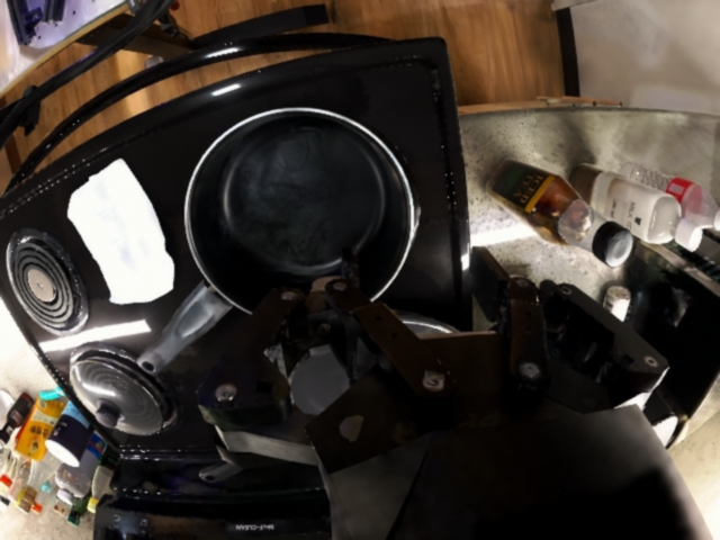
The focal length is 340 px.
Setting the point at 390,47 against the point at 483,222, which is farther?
the point at 483,222

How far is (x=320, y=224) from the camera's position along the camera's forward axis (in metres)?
0.357

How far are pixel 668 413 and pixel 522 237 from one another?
0.335 m

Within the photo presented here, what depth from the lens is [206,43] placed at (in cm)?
85.1

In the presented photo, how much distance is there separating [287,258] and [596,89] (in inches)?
52.23

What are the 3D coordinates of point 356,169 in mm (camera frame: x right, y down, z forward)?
(-4, -102, 333)

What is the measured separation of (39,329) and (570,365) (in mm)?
697

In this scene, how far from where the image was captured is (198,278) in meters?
0.386

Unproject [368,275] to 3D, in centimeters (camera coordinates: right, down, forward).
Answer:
(0.8, 0.5, 33.6)

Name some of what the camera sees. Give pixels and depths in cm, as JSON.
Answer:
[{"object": "brown syrup bottle", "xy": [547, 206], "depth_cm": 30.0}, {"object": "glass lid", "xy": [113, 388], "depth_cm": 41.3}, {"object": "black saucepan", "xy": [270, 162], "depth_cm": 32.0}, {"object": "white napkin", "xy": [105, 231], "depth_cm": 33.9}]

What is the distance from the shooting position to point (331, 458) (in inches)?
2.54

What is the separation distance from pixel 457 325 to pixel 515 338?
1.263 feet

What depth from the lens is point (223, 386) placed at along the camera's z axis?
7.5cm

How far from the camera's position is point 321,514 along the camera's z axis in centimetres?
41.6

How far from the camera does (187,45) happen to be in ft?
2.556

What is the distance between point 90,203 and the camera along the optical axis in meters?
0.318

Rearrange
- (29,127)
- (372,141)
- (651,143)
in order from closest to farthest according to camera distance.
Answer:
(29,127)
(372,141)
(651,143)

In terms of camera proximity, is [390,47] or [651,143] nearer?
[390,47]
